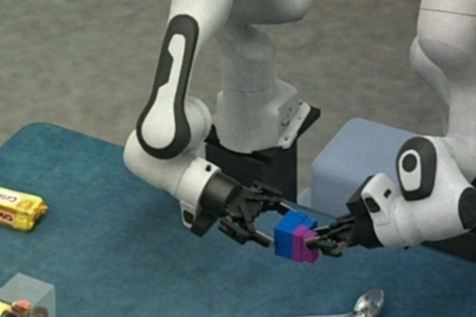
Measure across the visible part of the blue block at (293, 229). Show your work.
Real span ≈ 9.4 cm
Endpoints: (274, 254), (306, 214)
Span in pixels = √((306 - 274)² + (254 - 214)²) = 51 px
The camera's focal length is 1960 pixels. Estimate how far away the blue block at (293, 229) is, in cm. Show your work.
Distance = focal length × real span / span in pixels = 1960 × 9.4 / 51 = 361.3 cm
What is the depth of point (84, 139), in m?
4.148
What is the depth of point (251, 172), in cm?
406.7
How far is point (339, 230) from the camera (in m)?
3.463
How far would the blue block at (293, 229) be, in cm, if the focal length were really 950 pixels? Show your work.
Distance = focal length × real span / span in pixels = 950 × 9.4 / 51 = 175.1 cm
